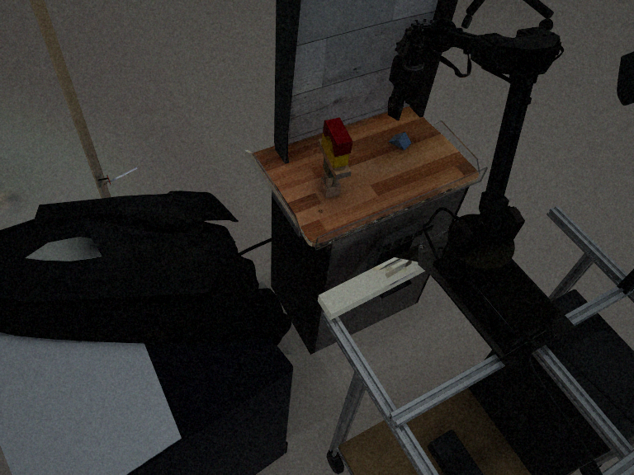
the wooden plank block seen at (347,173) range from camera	94.6 cm
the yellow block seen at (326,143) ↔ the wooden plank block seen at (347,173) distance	6.4 cm
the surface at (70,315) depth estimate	86.9 cm
